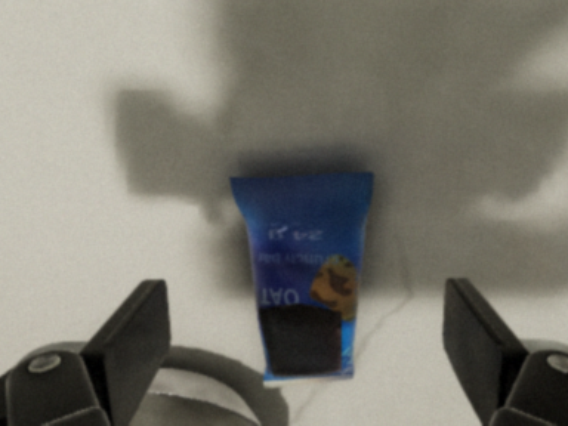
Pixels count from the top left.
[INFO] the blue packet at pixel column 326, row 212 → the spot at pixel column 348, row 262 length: 27 millimeters
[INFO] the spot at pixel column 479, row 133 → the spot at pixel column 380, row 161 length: 35 millimeters
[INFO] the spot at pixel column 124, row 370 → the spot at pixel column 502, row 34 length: 137 millimeters
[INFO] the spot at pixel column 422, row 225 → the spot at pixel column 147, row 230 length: 113 millimeters
